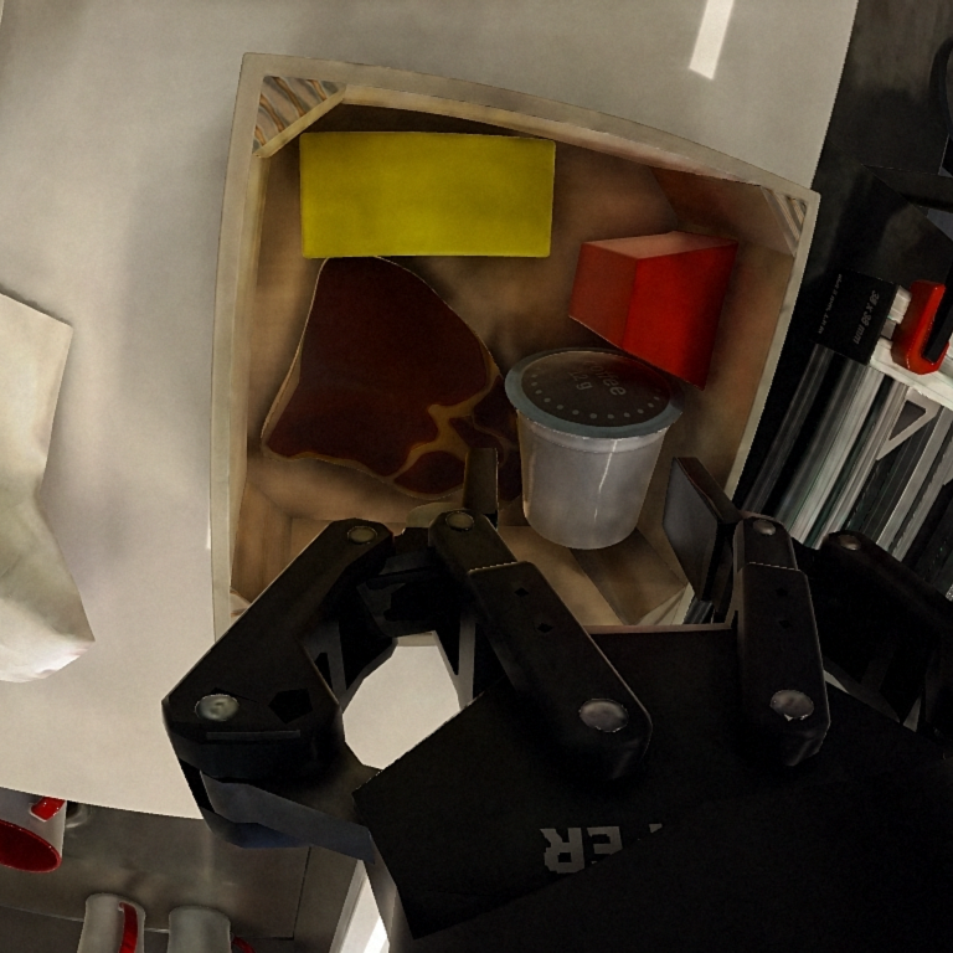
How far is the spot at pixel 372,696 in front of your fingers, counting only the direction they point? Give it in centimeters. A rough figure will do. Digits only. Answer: 3
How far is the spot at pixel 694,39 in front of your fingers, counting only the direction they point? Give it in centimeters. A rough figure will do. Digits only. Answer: 5
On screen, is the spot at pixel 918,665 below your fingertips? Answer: yes
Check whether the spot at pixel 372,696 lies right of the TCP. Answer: no
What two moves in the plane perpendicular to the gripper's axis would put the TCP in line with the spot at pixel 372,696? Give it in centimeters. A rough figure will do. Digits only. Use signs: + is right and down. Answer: -7, 12
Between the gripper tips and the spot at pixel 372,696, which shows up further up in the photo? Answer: the gripper tips
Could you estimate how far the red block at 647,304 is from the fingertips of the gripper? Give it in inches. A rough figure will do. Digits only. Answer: 2
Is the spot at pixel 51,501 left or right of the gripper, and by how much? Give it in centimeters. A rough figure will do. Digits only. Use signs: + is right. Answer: -17
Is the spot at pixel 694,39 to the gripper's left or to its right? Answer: right
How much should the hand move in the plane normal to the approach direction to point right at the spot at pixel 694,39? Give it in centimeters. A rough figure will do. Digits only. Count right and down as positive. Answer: 4, -13
